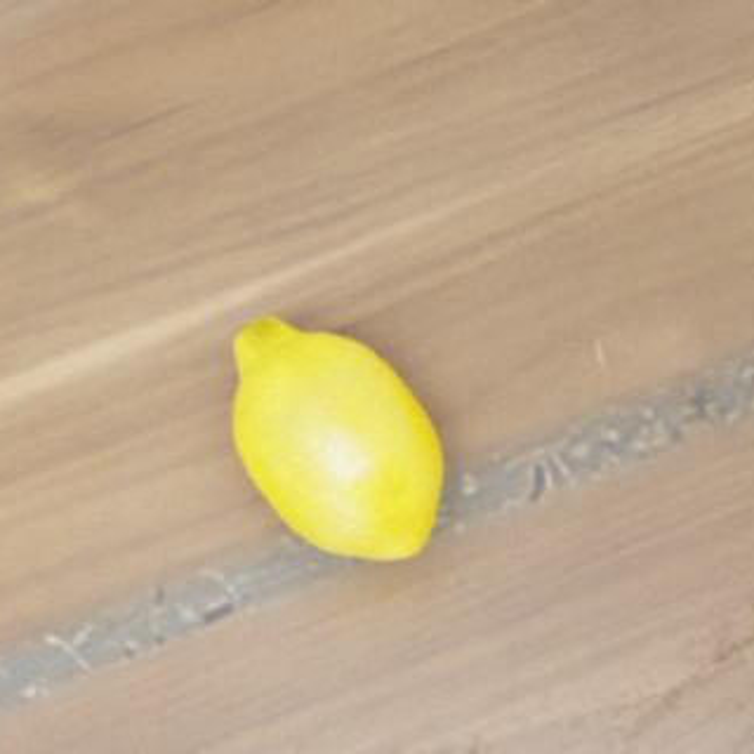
Question: Looking at the yellow lemon at pixel <312, 470>, how wide is it (cm)? Roughly is fine. Digits only.
Answer: 6

